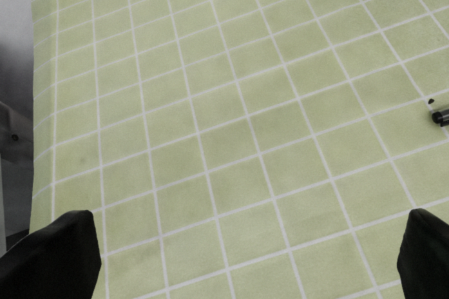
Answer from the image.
The horizontal and vertical correction to target point x=180, y=31 is 7.3 cm to the left and 1.6 cm up.
From the hand's current position, point x=417, y=65 is to the right.
To be level with point x=417, y=65, the gripper must still advance 21.2 cm.
